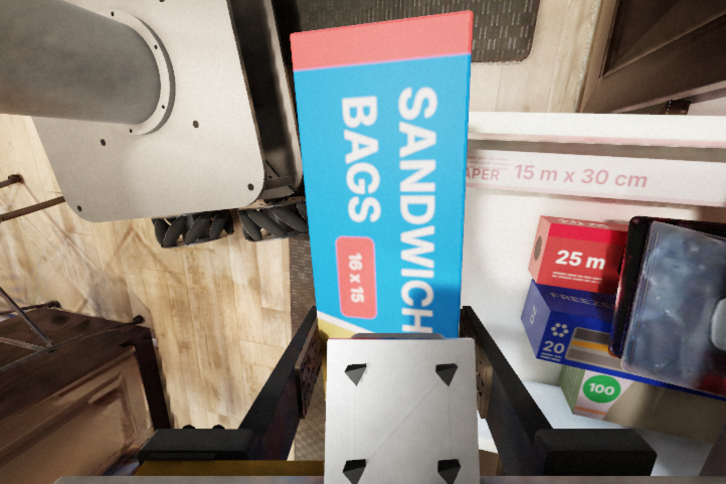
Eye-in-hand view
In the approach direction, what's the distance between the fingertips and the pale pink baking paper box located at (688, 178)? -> Around 129 millimetres to go.
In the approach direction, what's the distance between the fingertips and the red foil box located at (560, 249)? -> Around 154 millimetres to go.
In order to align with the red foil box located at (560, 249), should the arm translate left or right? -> For the red foil box located at (560, 249), it's right.
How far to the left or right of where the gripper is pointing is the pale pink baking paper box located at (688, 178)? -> For the pale pink baking paper box located at (688, 178): 261 millimetres to the right.
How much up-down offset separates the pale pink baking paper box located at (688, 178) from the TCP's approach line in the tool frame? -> Nudge it 67 millimetres up.
